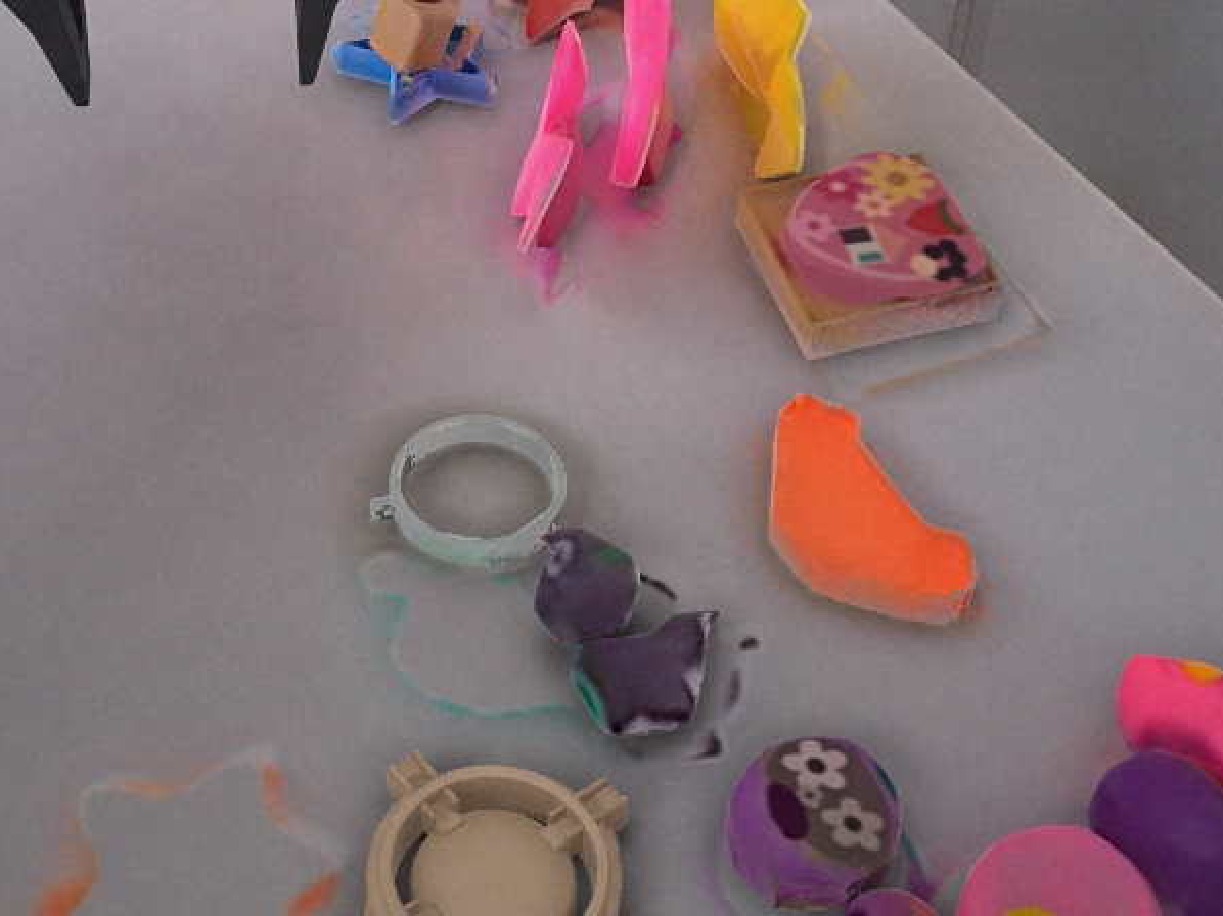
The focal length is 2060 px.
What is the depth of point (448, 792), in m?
0.417
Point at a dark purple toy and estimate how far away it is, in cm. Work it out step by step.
Position in the image: (643, 675)
Opposite edges: (536, 589), (699, 696)
Apparent span = sqrt((699 - 536)**2 + (696 - 589)**2) = 195 px
True span ~ 4.1 cm
Depth = focal length * true span / apparent span = 2060 * 4.1 / 195 = 43.3 cm
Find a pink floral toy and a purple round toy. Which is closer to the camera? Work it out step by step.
Pink floral toy: pixel (859, 275), depth ~ 52.7 cm
Purple round toy: pixel (786, 806), depth ~ 41.3 cm
Comparison: 41.3 < 52.7
Closer to the camera: purple round toy
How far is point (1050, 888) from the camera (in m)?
0.393
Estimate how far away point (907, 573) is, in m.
0.464
